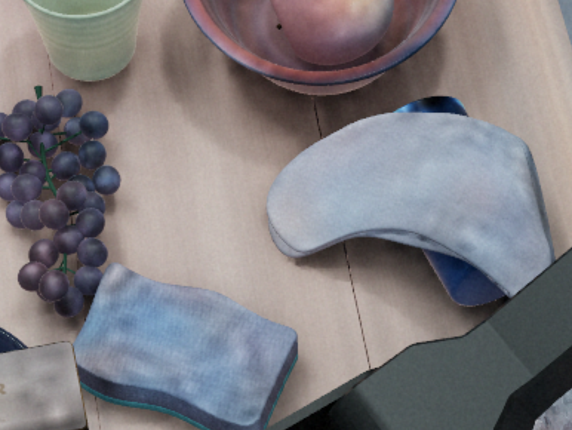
The distance from the camera to the dark purple grapes seen at [30, 280] comes out to 4 feet.
The camera sees the folded cloth seen at [378, 184] at a depth of 4 feet.
Along the camera's viewing axis, the peach seen at [317, 21] is 5 feet out.
